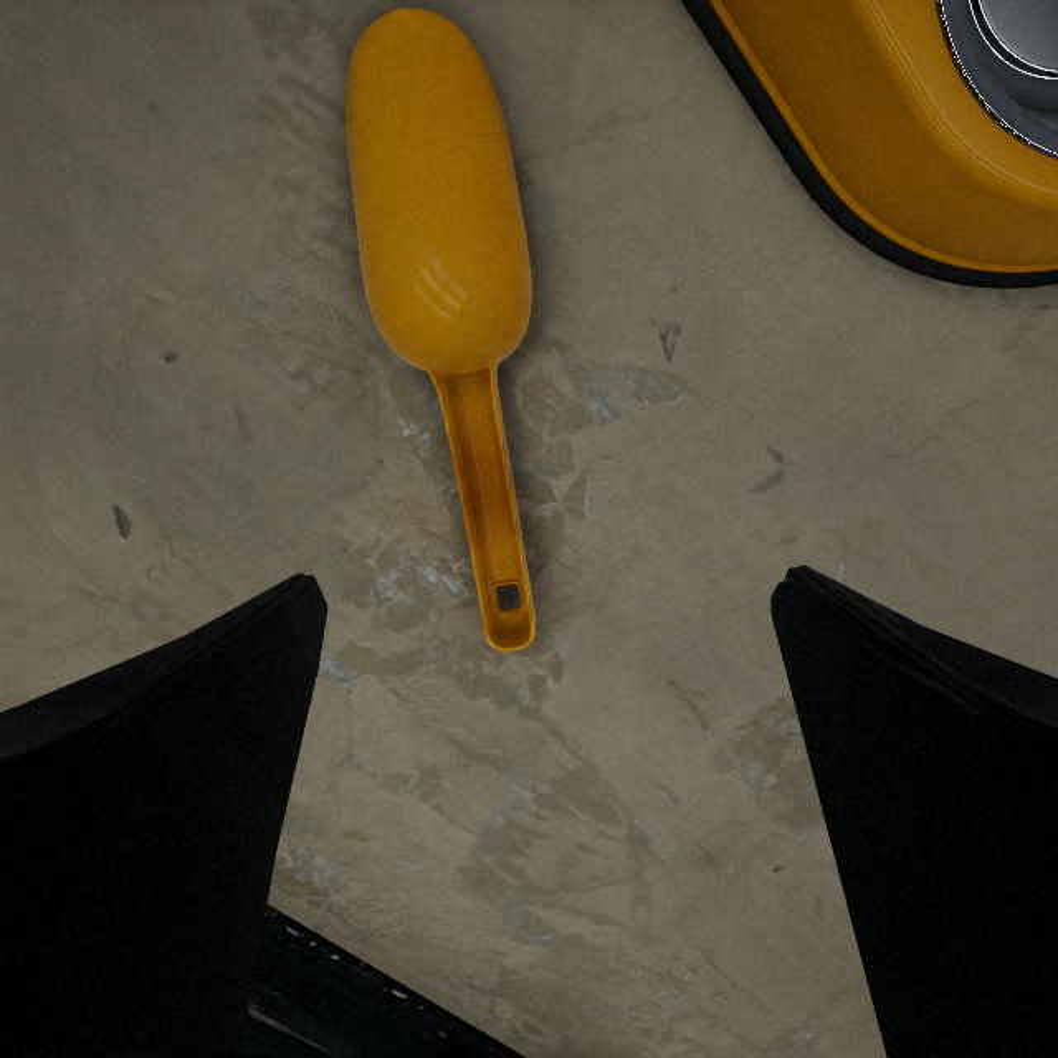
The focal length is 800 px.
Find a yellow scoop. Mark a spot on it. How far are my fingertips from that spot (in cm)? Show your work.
Where the fingertips would meet: pixel (543, 568), depth: about 14.4 cm
Yellow scoop: pixel (473, 301), depth: about 26.1 cm
Ahead = object depth - fingertip depth = 26.1 - 14.4 = 11.7 cm
Right of the fingertips: about -2.1 cm
Down from the fingertips: about -8.1 cm
Total distance = sqrt(ahead^2 + right^2 + down^2) = sqrt(11.7^2 + (-2.1)^2 + (-8.1)^2) = 14.4 cm
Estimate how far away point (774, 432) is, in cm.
32.2
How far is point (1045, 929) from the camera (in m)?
0.07
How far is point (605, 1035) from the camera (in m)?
0.46
